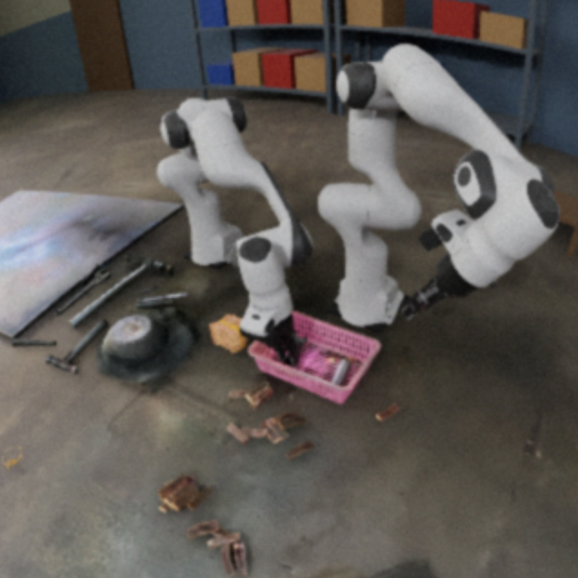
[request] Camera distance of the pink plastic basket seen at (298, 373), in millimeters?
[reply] 1102
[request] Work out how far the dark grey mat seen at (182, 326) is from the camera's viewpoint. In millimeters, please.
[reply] 1332
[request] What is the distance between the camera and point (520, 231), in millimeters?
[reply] 604
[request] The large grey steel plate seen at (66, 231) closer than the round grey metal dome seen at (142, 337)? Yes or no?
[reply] no
